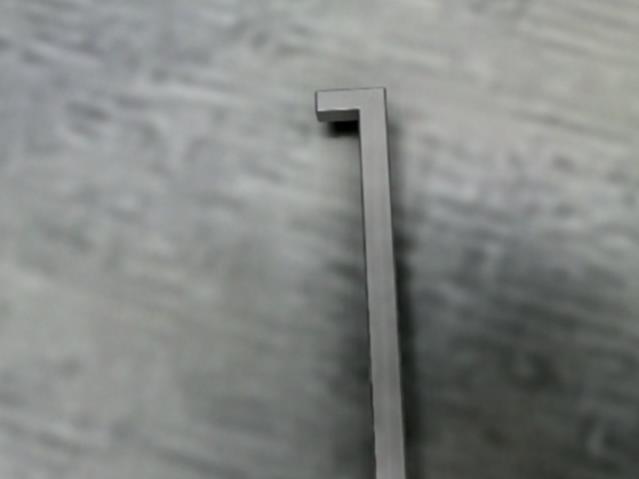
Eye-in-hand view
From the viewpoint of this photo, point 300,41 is 11.5 cm away.
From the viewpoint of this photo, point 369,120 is 10.1 cm away.
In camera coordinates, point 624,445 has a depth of 9.6 cm.
